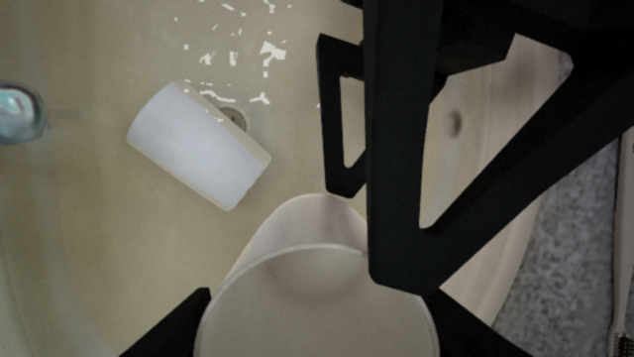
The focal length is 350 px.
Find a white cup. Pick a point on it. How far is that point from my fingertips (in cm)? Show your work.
Where the fingertips would meet: pixel (314, 299), depth ≈ 10.6 cm
White cup: pixel (214, 165), depth ≈ 25.4 cm
Forward = object depth - fingertip depth = 25.4 - 10.6 = 14.8 cm
Right of the fingertips ≈ -7.4 cm
Down from the fingertips ≈ -4.6 cm
Distance = sqrt(forward^2 + right^2 + down^2) = sqrt(14.8^2 + (-7.4)^2 + (-4.6)^2) = 17.2 cm
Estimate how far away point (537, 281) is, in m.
0.251
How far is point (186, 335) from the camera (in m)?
0.084
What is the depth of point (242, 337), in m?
0.125
